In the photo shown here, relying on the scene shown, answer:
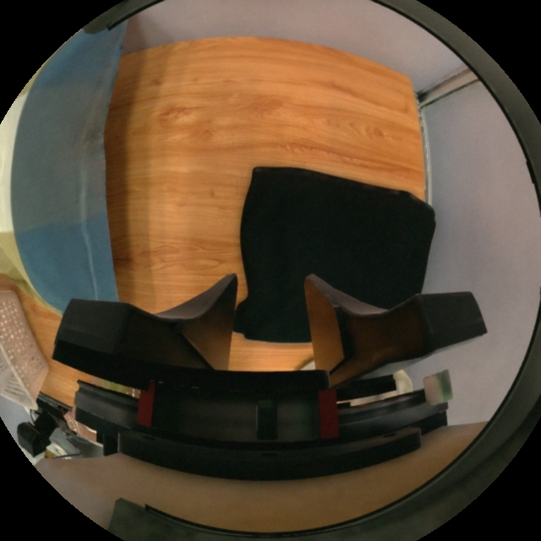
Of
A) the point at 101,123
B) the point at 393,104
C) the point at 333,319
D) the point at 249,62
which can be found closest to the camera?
the point at 333,319

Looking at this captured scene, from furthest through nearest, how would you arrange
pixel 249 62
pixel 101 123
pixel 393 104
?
pixel 393 104, pixel 249 62, pixel 101 123

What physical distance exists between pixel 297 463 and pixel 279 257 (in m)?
0.23

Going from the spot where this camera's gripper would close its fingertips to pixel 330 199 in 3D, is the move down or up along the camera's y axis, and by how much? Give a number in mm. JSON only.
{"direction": "up", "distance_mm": 86}

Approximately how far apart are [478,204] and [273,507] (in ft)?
1.26

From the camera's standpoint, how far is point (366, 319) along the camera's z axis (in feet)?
0.19

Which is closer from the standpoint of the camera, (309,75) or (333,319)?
(333,319)

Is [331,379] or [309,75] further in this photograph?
[309,75]

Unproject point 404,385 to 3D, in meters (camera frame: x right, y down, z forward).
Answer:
(0.231, 0.199, 0.277)

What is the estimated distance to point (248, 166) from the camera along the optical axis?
223 mm

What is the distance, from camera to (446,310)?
33 mm

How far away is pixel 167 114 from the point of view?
194 mm

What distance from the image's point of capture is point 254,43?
6.93 inches

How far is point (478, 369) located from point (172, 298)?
0.46 meters

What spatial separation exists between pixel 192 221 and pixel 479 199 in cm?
40.9

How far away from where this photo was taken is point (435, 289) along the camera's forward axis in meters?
0.30

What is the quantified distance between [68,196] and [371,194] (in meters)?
0.34

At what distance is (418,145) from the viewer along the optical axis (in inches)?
9.18

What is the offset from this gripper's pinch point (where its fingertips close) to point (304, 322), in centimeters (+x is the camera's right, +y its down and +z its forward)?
(4.5, 6.5, 12.0)

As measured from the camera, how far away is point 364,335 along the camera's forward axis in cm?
6.0

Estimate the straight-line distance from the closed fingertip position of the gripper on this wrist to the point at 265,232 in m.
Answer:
0.10

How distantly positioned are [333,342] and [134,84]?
37.7 cm

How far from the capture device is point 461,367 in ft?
0.71

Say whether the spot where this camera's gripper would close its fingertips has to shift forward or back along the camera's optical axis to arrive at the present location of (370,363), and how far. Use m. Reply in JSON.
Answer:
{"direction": "back", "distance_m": 0.090}

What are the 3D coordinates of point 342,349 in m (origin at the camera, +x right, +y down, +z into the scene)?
(0.027, 0.030, 0.072)

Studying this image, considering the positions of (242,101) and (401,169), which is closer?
(242,101)

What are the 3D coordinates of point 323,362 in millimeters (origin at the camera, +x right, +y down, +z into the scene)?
(27, 47, 100)
